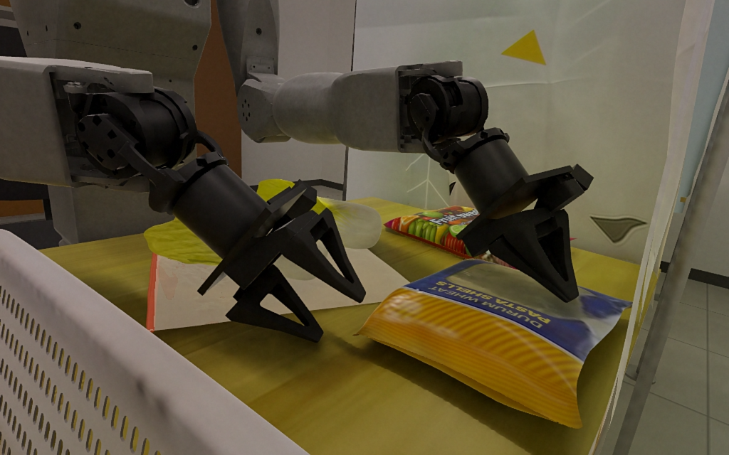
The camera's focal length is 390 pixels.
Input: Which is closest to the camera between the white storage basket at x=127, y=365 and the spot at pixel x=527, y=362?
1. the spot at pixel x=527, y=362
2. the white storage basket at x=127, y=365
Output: 2.
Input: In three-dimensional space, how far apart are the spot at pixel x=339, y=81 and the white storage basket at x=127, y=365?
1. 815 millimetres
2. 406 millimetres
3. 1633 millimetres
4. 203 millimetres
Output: 2.
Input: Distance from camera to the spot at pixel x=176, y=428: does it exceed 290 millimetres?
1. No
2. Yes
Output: 1.
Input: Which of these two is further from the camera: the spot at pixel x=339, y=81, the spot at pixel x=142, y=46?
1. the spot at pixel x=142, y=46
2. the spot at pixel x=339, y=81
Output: 1.
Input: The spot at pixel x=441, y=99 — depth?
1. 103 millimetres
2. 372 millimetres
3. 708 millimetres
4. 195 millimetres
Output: 2.
